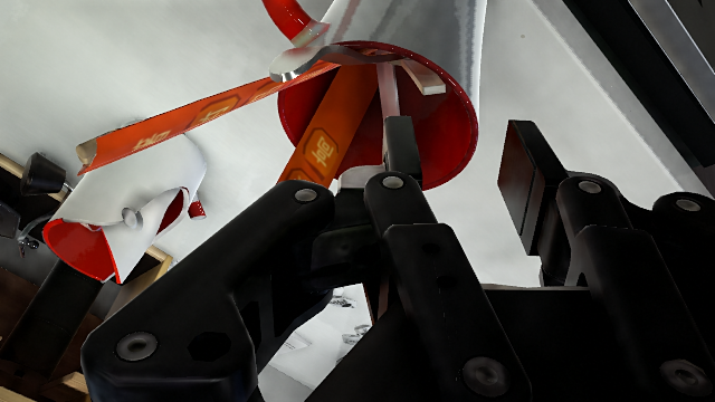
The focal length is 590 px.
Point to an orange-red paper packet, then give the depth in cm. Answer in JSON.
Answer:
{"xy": [124, 141], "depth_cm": 18.0}

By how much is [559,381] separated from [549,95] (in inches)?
12.29

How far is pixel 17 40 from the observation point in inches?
17.26

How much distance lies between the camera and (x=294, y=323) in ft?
0.40

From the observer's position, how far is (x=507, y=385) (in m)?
0.07

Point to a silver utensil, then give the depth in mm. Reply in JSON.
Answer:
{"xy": [284, 64], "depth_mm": 203}

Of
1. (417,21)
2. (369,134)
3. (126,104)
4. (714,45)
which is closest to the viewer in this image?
(417,21)

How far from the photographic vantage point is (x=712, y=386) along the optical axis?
0.07m

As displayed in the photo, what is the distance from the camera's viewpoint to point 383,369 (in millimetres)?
84

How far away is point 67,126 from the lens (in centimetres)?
50.6

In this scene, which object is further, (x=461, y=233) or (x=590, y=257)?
(x=461, y=233)

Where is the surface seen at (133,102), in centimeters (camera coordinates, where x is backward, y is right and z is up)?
(-46.2, -17.4, 7.7)

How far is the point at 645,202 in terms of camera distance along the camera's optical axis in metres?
0.42

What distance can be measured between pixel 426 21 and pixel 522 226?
0.12 m

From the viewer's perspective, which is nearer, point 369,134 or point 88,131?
point 369,134

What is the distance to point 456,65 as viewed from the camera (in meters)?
0.24

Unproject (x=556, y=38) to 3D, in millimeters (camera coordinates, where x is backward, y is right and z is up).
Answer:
(-335, 113, 92)

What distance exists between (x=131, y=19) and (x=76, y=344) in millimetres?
407

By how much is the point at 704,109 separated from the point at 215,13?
1.135 feet
